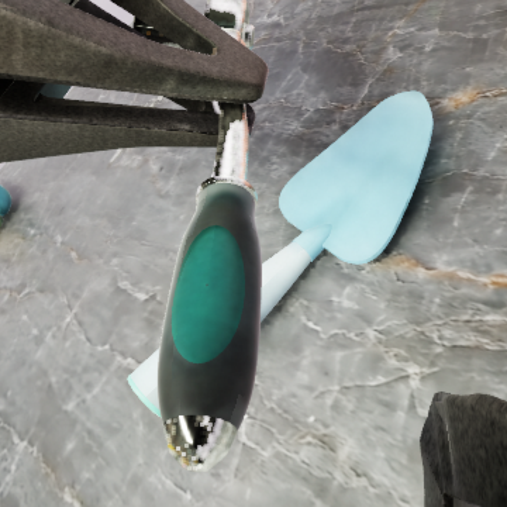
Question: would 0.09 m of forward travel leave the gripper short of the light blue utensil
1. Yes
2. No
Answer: 1

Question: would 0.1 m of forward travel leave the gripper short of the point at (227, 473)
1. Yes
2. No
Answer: 1

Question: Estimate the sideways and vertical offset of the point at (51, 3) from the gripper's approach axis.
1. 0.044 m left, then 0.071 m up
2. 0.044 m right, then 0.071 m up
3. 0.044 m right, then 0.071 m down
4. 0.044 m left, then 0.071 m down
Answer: 1

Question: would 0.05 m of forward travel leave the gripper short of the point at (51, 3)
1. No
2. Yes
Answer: 2

